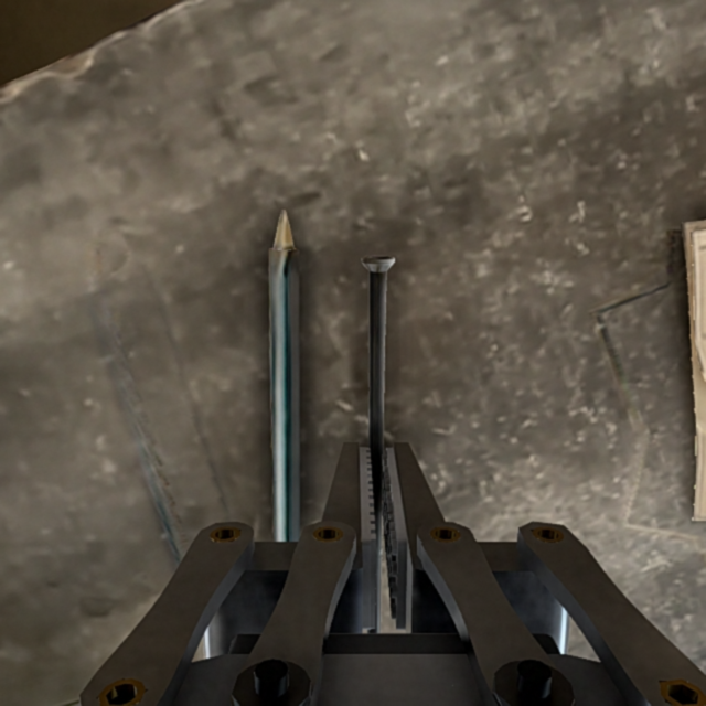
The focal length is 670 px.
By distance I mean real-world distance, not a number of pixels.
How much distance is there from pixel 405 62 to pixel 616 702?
16.3 centimetres

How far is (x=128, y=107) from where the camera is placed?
0.631 feet

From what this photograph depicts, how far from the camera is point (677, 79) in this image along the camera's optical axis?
7.48 inches

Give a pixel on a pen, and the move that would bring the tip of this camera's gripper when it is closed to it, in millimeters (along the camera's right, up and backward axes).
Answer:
(289, 270), offset (-25, 61, -1)

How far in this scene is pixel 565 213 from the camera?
0.653 ft

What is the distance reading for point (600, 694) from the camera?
3.81 inches

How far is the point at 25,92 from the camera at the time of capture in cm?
19.1

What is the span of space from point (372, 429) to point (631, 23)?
134mm

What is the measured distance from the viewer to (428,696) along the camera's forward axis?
9.6 centimetres

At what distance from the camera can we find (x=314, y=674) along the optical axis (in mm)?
94

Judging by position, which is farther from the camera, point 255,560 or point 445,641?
point 255,560

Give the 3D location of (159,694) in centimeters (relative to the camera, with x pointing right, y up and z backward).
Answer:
(-2.6, -4.6, -9.0)

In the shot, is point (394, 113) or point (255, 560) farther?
point (394, 113)

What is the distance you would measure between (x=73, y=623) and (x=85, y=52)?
0.18 metres

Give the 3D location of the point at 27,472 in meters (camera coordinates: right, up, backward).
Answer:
(-0.106, -0.039, -0.219)

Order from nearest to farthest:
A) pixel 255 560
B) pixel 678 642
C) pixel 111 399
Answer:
pixel 255 560 < pixel 111 399 < pixel 678 642

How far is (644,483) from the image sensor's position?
21.9 centimetres

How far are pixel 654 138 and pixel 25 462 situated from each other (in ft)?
0.71
